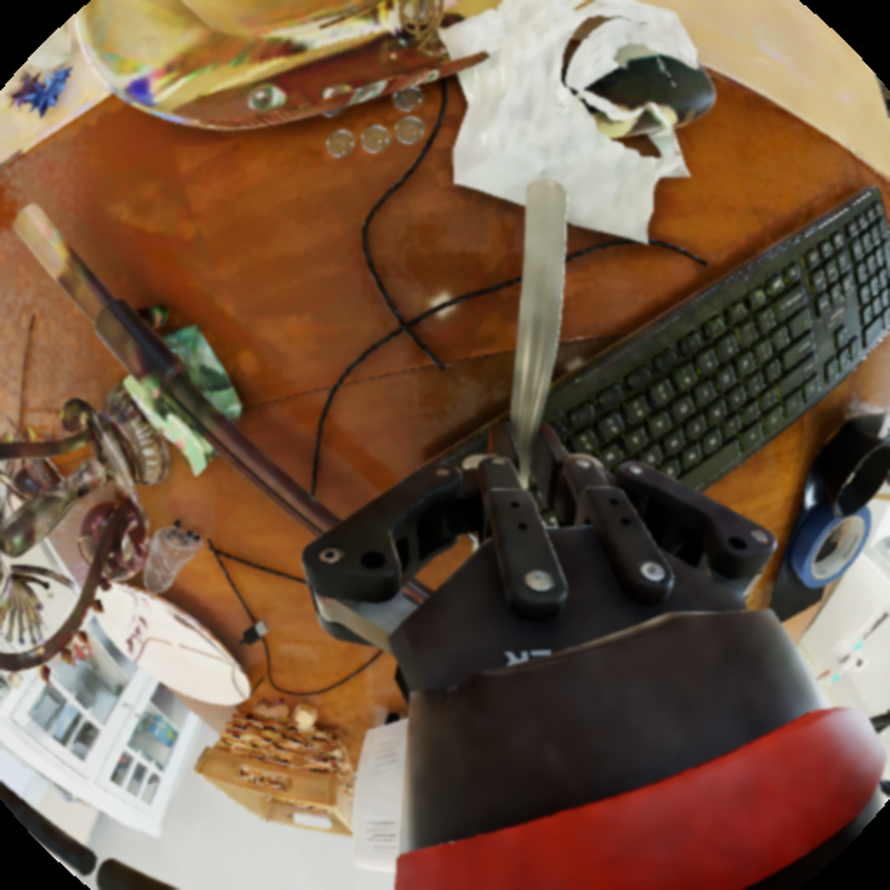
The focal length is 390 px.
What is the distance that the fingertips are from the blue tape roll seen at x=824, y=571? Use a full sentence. The straight-line distance between the gripper tips and the blue tape roll is 423 millimetres.
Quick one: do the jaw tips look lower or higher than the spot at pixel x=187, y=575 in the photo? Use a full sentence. The jaw tips are higher in the photo.
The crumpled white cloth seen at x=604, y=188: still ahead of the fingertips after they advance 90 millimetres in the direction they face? No.
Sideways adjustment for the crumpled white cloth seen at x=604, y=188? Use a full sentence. The left/right displacement of the crumpled white cloth seen at x=604, y=188 relative to the tool tip is 48 millimetres to the right.
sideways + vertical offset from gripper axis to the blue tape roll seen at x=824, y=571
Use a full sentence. To center the blue tape roll seen at x=824, y=571 on the tool axis, the gripper moves 386 millimetres to the right and 169 millimetres down.
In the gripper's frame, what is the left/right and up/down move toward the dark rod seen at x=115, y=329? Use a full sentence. Getting the TCP in line with the dark rod takes 215 millimetres to the left and 64 millimetres up.
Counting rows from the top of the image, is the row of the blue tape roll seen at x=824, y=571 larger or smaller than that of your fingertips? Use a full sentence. The row number is larger for the blue tape roll seen at x=824, y=571.
